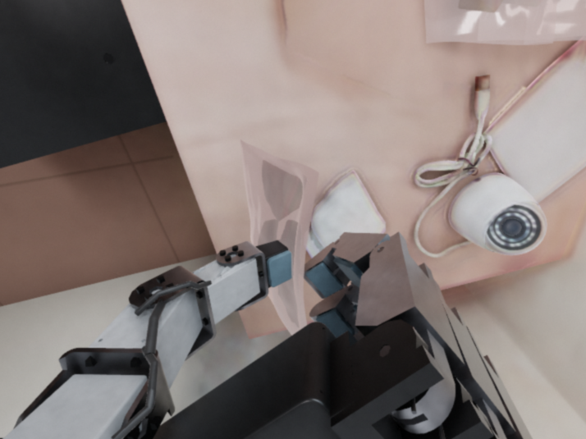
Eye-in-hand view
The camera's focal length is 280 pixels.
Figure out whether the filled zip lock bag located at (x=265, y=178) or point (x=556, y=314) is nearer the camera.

The filled zip lock bag located at (x=265, y=178), I think.

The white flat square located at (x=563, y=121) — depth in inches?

11.2 in or so.

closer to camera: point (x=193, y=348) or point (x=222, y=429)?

Point (x=222, y=429), by the look of it.

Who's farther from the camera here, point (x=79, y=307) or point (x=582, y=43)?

Point (x=79, y=307) is the more distant one.

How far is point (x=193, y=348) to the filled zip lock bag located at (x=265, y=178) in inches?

Around 4.3 in, point to point.

